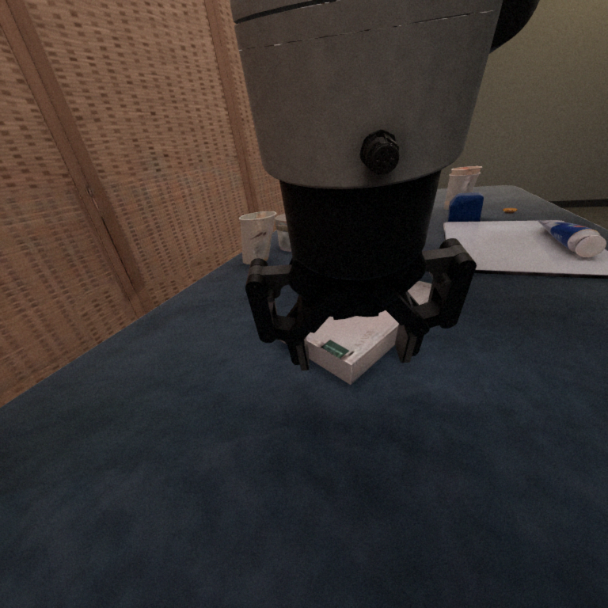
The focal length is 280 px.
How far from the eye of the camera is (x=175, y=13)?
0.719 m

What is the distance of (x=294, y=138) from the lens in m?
0.092

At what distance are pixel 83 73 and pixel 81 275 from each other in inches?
17.72

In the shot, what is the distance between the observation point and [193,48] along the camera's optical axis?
30.38 inches

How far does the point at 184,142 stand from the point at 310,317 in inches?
34.18

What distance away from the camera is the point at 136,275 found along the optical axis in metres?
0.786

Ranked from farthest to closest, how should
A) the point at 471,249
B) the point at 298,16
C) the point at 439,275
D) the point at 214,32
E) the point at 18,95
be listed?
1. the point at 214,32
2. the point at 18,95
3. the point at 471,249
4. the point at 439,275
5. the point at 298,16

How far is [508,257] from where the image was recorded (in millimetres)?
432

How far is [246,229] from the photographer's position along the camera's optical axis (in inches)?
20.21

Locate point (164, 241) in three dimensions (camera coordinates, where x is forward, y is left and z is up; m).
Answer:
(0.828, 0.420, 0.187)

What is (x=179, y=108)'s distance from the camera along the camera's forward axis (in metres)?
0.778

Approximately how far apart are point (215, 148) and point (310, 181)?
3.130ft

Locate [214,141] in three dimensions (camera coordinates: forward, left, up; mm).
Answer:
(879, 284, 519)

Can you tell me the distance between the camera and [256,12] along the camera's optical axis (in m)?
0.076

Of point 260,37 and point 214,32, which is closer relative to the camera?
point 260,37

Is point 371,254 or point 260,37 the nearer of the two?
point 260,37

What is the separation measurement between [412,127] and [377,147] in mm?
16
